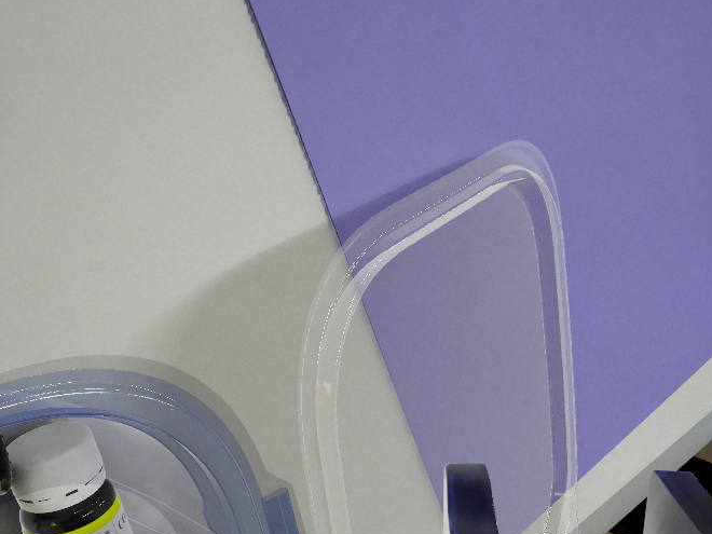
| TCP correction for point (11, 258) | left by 4.7 inches, up by 1.4 inches |
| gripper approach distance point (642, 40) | 7.9 inches |
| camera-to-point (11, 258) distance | 8.5 inches |
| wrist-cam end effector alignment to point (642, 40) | right by 2.3 inches, up by 3.6 inches |
